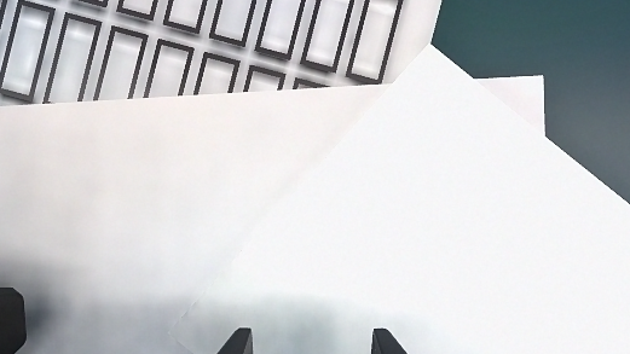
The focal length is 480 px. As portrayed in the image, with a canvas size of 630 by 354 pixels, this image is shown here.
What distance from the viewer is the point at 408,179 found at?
13.6 centimetres

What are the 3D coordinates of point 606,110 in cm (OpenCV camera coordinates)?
(8.7, -2.0, 14.1)

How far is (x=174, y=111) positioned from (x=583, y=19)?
12.2 centimetres

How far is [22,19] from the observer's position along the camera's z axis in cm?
13.8

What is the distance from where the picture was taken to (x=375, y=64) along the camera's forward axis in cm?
13.8

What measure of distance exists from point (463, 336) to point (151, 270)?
3.61 inches

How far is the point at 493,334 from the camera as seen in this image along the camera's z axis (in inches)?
5.44

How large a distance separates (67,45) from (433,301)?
0.127 m

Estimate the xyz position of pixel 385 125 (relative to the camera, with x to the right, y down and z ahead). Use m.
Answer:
(0.020, -0.015, 0.136)

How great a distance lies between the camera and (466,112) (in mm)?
136

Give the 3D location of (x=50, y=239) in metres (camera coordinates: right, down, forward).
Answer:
(-0.075, 0.018, 0.138)

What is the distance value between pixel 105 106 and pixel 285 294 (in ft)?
0.241

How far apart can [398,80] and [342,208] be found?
4.0 centimetres

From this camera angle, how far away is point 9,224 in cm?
13.8

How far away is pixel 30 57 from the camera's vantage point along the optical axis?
0.452ft

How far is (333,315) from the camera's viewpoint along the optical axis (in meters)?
0.137

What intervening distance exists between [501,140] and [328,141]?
0.163 feet

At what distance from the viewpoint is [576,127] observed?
14.1 centimetres
